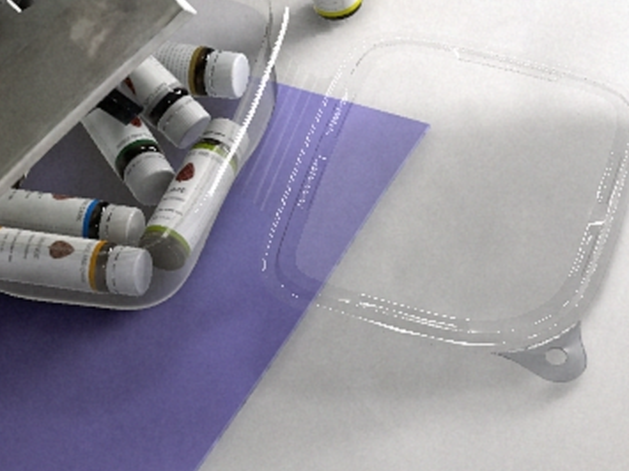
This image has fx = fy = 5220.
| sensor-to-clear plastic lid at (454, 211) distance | 2.3 m |
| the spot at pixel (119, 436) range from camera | 2.3 m |
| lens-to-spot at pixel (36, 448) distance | 2.3 m |
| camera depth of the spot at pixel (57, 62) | 2.2 m |
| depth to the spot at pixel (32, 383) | 2.3 m |
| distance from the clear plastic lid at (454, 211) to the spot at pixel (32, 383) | 0.2 m |
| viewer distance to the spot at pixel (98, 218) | 2.4 m |
